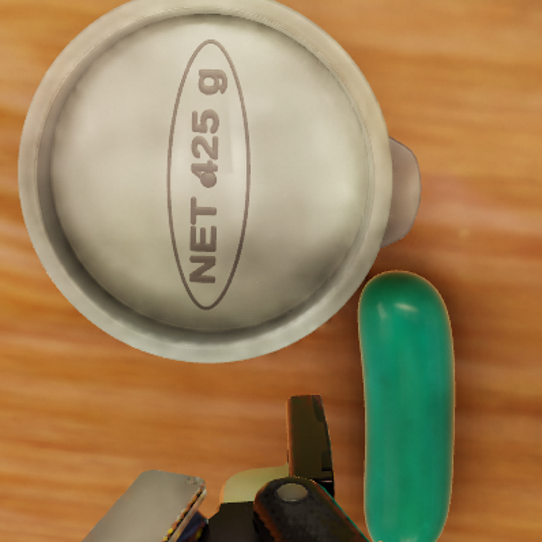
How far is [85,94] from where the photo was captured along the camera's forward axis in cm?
14.0

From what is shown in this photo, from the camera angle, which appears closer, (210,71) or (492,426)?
(210,71)

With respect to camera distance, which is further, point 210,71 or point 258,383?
point 258,383

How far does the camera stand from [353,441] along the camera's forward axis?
207 millimetres

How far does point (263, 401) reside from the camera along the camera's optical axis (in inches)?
8.05

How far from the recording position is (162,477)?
116 millimetres

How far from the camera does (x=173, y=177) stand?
14.3 centimetres

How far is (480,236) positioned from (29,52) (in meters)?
0.119

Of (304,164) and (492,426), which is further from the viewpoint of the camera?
(492,426)

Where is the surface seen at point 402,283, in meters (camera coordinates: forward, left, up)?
(0.176, -0.030, -0.003)

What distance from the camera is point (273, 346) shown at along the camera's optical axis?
0.142 meters

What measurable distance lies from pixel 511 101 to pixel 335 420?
91 mm

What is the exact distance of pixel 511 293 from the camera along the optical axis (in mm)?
197

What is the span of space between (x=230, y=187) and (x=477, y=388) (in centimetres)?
9.7

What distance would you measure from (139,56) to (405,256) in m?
0.088

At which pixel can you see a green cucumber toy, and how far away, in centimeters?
[405,451], 18.4 centimeters

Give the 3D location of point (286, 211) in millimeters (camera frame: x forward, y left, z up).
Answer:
(144, -3, 11)

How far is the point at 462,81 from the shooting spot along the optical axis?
0.185m
